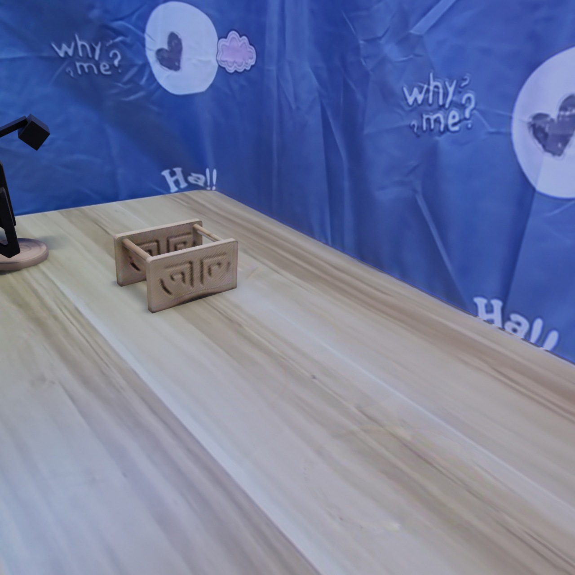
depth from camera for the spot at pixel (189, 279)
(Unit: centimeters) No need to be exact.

57 cm

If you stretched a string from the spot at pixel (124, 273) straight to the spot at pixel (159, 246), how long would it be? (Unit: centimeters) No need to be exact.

5 cm

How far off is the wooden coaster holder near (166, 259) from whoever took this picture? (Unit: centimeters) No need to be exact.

54 cm

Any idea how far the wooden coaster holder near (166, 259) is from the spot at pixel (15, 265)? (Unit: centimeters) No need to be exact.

20 cm

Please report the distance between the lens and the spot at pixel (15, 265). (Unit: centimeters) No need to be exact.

62 cm

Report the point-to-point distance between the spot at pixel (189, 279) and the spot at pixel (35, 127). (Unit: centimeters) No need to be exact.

24 cm

